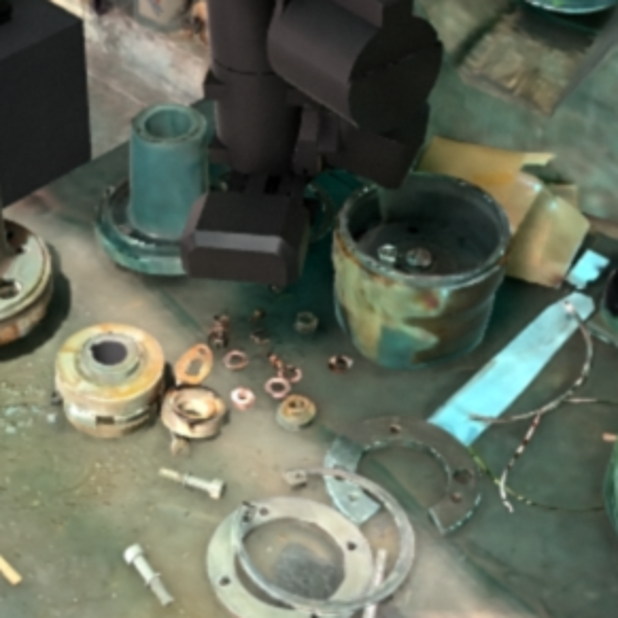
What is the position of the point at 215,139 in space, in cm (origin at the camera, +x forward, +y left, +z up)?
(72.6, 5.1, 9.2)

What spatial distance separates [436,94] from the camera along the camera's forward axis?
2.850 feet

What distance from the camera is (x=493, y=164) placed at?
2.776ft

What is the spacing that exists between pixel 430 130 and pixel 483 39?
6.7 cm

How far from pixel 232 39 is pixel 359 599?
0.280m

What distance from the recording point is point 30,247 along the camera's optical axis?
75.8 centimetres

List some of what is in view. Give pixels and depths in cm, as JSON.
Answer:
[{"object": "light blue strip", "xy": [529, 353], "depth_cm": 78.5}]

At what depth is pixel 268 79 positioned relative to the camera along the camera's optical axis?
680mm

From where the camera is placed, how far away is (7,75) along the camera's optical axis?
39.26 inches

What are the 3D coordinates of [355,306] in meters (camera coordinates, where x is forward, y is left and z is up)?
(0.753, -0.025, 0.001)

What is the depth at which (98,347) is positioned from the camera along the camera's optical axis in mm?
720

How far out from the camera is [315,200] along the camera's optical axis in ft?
2.430

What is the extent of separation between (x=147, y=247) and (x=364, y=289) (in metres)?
0.144

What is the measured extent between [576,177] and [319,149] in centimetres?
23.1

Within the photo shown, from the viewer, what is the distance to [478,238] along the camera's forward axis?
0.788 metres

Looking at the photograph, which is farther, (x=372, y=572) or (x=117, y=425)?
(x=117, y=425)
